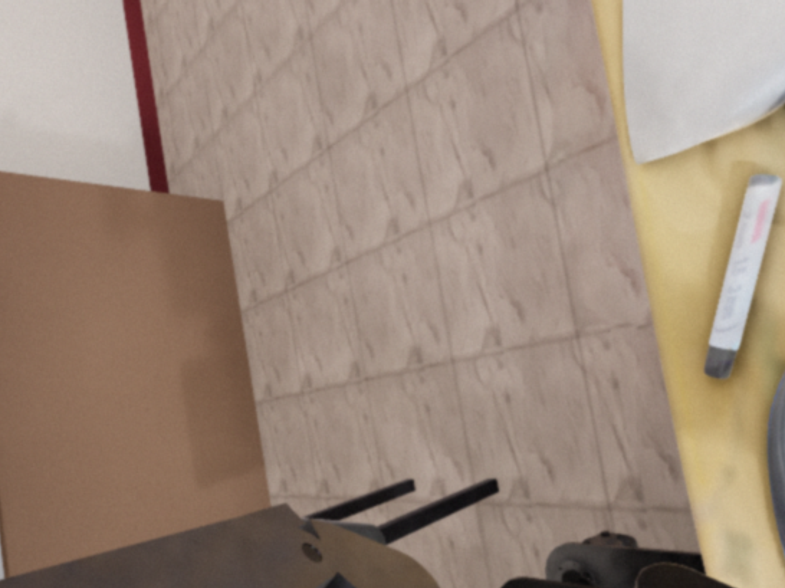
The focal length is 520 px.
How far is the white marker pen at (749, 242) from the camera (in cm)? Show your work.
Actual size: about 10.3 cm
Endpoints: (723, 349), (767, 174)
Apparent size = sqrt((767 - 723)^2 + (349 - 174)^2) = 180 px
Distance from the camera = focal length * actual size / apparent size = 520 * 10.3 / 180 = 29.8 cm
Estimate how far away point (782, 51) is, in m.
0.275
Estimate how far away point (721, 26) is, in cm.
29.1
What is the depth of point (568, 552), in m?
1.057
